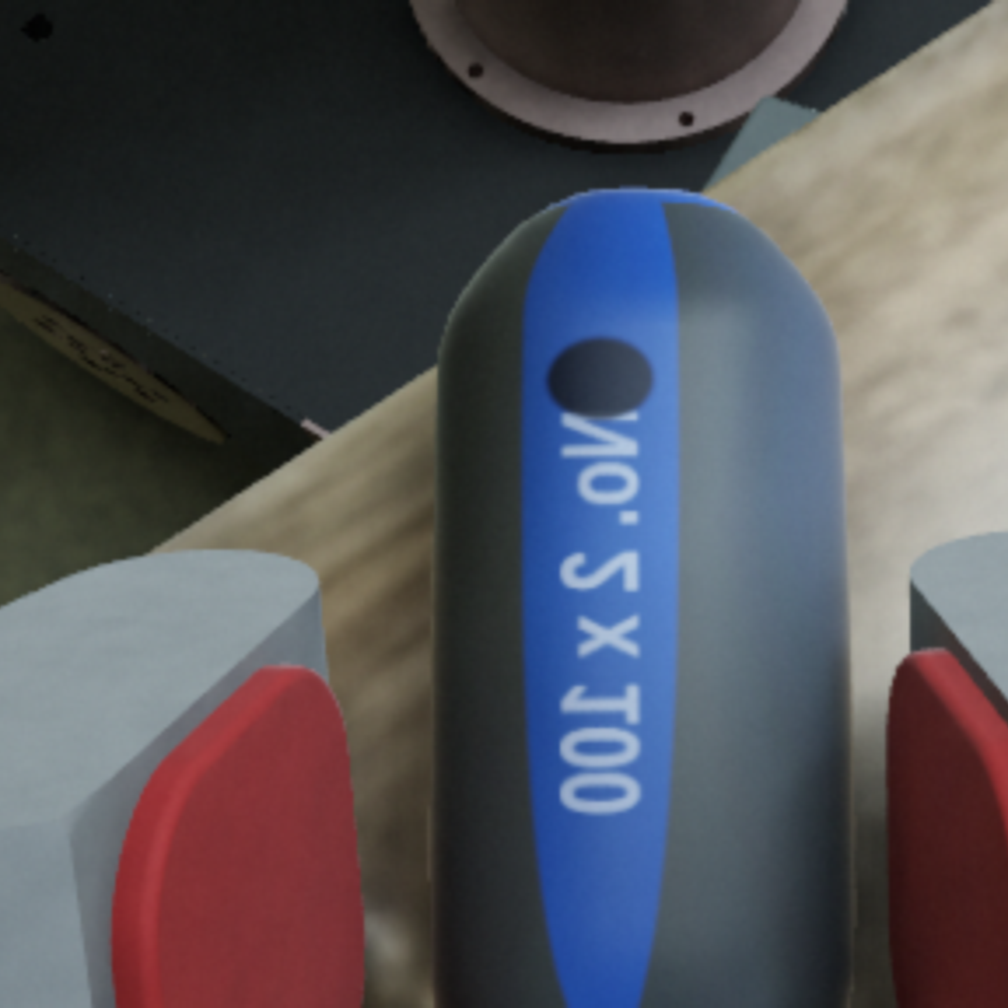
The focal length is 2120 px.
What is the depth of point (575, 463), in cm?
14.8
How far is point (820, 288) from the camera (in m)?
0.186
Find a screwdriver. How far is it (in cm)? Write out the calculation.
Pixel: (614, 561)
Edge pixels: (431, 598), (850, 598)
Size in pixels = 850 − 431 = 419 px
Physical size ≈ 3.0 cm
Distance from the camera = focal length × physical size ÷ size in pixels = 2120 × 3.0 ÷ 419 = 15.2 cm
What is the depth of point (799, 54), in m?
0.867
